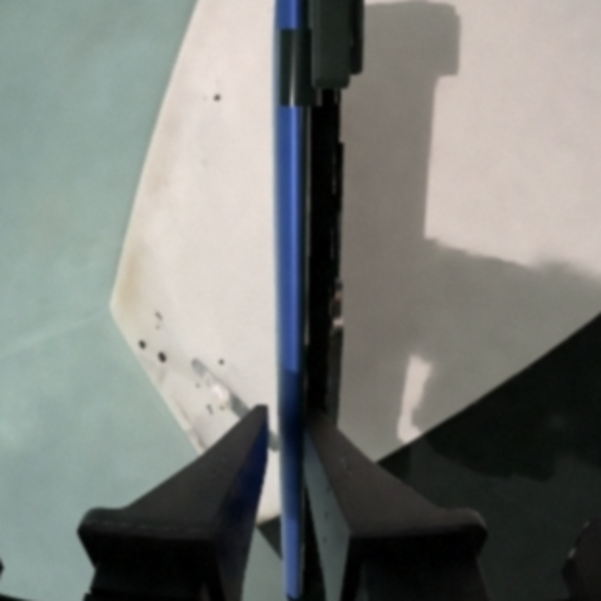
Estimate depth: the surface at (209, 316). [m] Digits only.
0.400
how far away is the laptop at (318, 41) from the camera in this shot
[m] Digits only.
0.090
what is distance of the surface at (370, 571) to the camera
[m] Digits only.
0.087
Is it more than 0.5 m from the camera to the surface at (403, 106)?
No.
